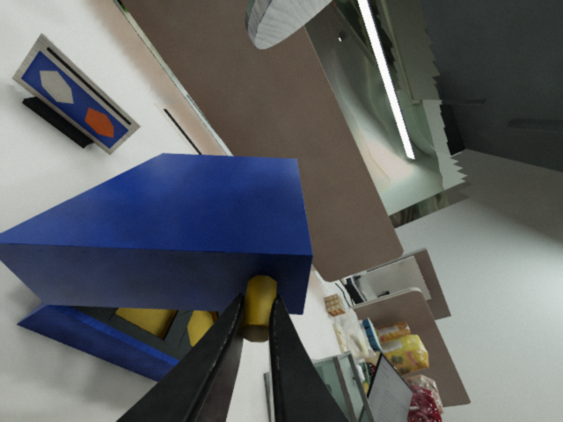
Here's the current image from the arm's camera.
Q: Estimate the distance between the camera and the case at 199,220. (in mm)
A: 120 mm
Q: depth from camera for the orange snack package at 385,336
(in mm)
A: 830 mm
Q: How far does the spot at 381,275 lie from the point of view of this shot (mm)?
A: 1081 mm
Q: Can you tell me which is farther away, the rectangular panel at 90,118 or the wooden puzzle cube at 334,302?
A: the wooden puzzle cube
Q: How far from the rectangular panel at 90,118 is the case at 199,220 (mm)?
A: 235 mm
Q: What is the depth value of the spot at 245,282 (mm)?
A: 110 mm
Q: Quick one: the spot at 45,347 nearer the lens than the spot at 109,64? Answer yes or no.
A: yes
